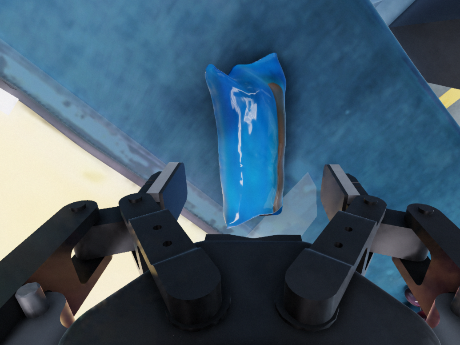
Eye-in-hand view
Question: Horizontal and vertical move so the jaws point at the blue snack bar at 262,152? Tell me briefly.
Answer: Approximately 0.2 inches to the right and 0.2 inches up.

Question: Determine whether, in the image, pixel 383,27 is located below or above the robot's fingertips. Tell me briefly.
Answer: Pixel 383,27 appears above the robot's fingertips in the image.

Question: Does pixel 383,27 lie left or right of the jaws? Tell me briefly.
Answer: Right, that's it.

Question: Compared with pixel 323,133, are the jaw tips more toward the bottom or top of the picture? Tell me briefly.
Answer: The jaw tips are closer to the bottom edge than pixel 323,133.

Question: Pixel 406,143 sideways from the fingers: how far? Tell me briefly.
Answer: Something like 4.6 inches to the right.

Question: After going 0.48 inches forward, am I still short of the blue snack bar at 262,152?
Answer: Yes

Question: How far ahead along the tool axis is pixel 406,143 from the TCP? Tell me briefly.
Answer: 2.6 inches.

